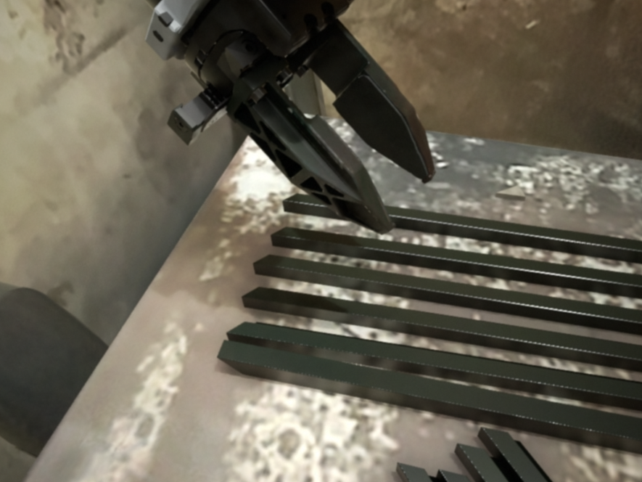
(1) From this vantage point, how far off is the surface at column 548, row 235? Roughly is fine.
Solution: Depth: 29 cm.
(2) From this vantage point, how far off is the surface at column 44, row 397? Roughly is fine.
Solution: Depth: 38 cm.
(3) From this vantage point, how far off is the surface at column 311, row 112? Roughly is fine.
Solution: Depth: 104 cm.
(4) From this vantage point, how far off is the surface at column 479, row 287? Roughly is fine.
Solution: Depth: 27 cm.
